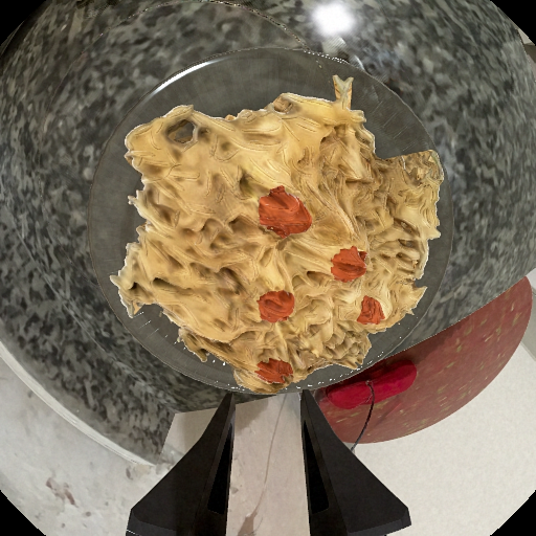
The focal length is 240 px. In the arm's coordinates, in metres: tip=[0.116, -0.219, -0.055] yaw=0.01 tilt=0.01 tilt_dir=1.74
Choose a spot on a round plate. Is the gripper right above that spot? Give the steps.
Round plate: pixel (107, 221)
Going straight down, the gripper lands at: (267, 372)
Offset right in the image: about -0.089 m
Offset up in the image: about 0.080 m
Image right, in the arm's axes = (cos(yaw), sin(yaw)) = (cos(0.01), sin(0.01)) = (1.000, 0.010)
Image up, in the arm's axes = (-sin(yaw), cos(yaw)) = (-0.010, 1.000)
Move = offset right * image right + offset up * image up = -0.089 * (1.000, 0.010) + 0.080 * (-0.010, 1.000) = (-0.090, 0.079) m
Goal = tip + move = (0.116, -0.219) + (-0.090, 0.079) = (0.026, -0.140) m
Distance to move = sqrt((-0.090)^2 + 0.079^2) = 0.120 m
Lined up (within 0.02 m)? 0.120 >= 0.02, so no
